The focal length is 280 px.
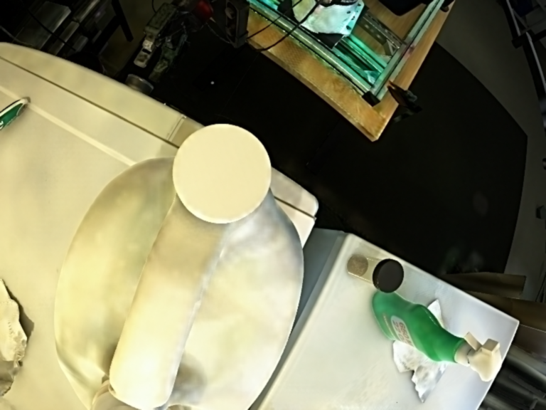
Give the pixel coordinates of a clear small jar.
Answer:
(364, 270)

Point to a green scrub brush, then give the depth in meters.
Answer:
(6,115), 0.262 meters

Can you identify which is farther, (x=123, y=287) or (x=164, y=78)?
(x=164, y=78)

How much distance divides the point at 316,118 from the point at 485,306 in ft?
3.986

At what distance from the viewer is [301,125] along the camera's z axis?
144.3 cm

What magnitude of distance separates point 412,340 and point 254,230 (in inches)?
15.34

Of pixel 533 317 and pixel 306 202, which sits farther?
pixel 533 317

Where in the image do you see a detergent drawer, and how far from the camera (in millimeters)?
[294,190], 363 millimeters

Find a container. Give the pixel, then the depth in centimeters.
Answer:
(215, 159), 9.0 centimeters

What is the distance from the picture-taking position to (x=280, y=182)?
1.180 ft

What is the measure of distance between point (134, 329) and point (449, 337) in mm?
399

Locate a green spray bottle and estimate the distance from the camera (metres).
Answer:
(432, 342), 0.333 metres

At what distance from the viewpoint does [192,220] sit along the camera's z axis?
4.18 inches

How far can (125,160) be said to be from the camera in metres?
0.323

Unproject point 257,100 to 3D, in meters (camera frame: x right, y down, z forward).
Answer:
(-0.084, -0.548, 1.403)

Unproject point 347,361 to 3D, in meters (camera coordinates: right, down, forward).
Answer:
(0.141, 0.297, 0.460)

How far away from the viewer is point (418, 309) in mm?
364

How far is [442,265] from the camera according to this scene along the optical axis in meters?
1.592

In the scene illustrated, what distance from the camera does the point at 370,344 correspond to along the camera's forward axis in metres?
0.471

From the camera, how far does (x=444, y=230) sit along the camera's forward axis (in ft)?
5.266

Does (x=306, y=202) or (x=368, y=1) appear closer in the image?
(x=306, y=202)

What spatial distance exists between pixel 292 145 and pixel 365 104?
30.91 inches
